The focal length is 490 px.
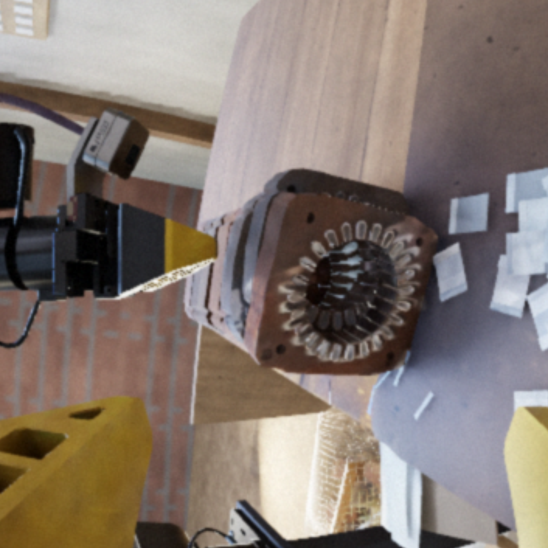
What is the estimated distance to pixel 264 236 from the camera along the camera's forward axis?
0.316 metres

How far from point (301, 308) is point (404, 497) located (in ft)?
0.578

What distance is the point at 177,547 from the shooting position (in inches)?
16.37

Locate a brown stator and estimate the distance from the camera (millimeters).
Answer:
(291,225), 296 millimeters

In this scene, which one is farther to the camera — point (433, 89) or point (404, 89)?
point (404, 89)

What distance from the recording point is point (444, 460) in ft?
0.997

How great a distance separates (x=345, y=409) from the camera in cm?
42.7

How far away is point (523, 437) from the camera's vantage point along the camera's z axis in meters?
0.083

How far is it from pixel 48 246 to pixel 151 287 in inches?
3.14

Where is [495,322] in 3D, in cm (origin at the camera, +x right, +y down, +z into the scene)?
(13.8, 3.0, 28.5)

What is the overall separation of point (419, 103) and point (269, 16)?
52.7cm

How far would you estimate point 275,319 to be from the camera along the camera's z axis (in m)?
0.306

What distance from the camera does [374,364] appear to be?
34.4cm

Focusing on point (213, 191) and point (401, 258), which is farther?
point (213, 191)

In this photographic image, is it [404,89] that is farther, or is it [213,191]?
[213,191]

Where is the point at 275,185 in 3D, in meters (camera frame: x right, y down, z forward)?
(0.001, -0.060, 0.333)

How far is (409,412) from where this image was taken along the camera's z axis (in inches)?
13.54

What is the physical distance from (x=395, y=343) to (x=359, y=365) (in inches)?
1.26
